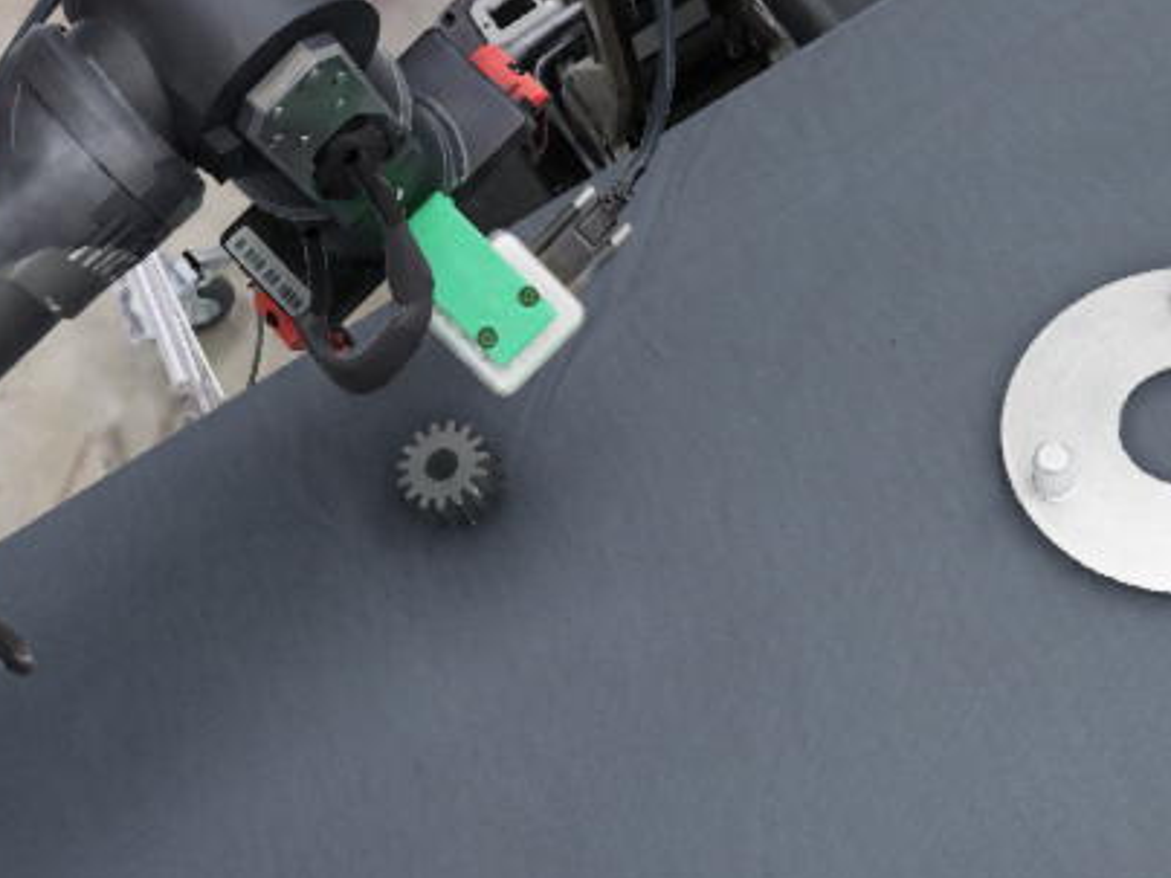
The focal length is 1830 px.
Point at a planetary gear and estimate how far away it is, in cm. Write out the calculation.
Position in the image: (415, 479)
Opposite edges: (416, 432), (478, 509)
Span in pixels = √((478 - 416)² + (509 - 432)²) = 99 px
Actual span ≈ 4.4 cm
Distance from the camera = focal length · actual span / span in pixels = 1830 · 4.4 / 99 = 81.3 cm
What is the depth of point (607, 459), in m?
0.80
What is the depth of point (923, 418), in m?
0.75
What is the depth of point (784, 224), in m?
0.81
